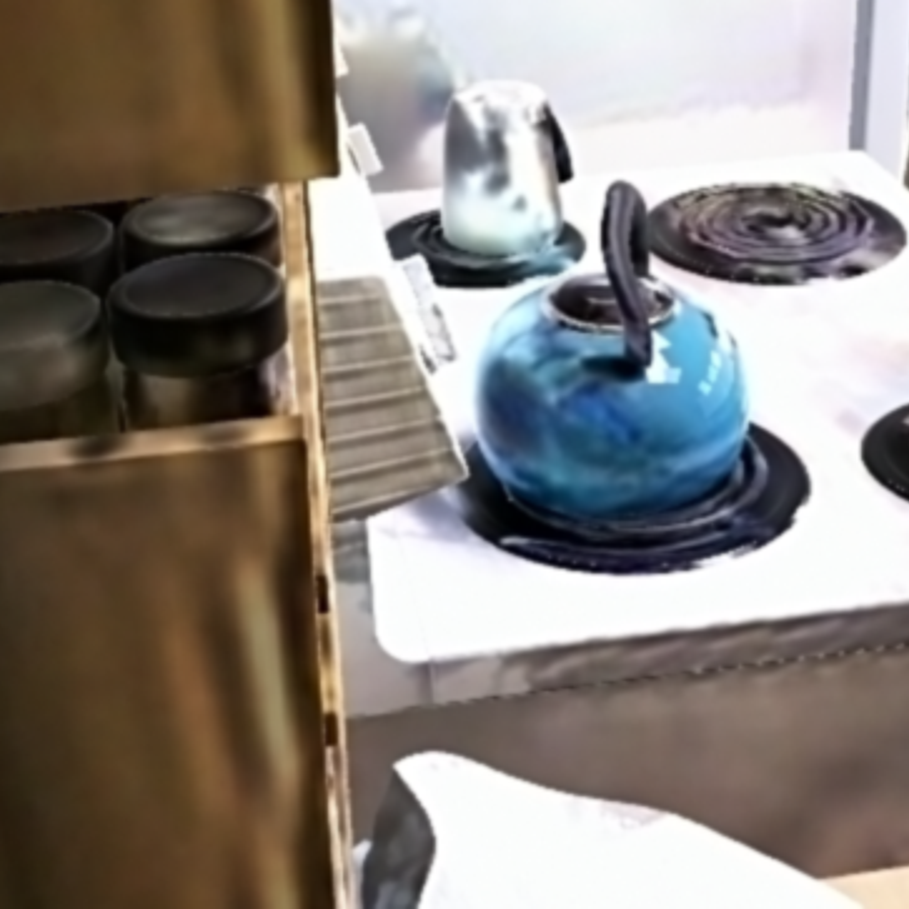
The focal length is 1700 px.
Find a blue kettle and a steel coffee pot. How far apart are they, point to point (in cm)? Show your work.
Blue kettle: pixel (537, 389), depth ≈ 107.1 cm
Steel coffee pot: pixel (527, 164), depth ≈ 146.6 cm
Offset across the image ≈ 17.6 cm
Depth offset = 146.6 - 107.1 = 39.5 cm
Distance = sqrt(offset across the image^2 + depth offset^2) = sqrt(17.6^2 + 39.5^2) = 43.2 cm
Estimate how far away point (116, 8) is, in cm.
31.8
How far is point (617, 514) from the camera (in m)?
1.086
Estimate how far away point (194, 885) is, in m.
0.398
